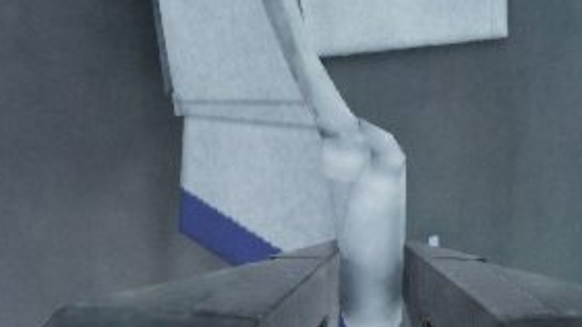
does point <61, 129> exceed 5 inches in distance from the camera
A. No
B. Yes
B.
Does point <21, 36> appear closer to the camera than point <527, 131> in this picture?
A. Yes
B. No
A.
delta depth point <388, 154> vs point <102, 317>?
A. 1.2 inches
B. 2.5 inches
B.
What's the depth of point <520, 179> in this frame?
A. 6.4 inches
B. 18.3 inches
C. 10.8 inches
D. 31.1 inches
B.
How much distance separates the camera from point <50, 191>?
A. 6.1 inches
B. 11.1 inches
B.
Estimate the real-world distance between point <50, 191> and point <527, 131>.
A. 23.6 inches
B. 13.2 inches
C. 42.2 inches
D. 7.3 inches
B.
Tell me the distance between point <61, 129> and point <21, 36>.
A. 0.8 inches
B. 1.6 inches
B.
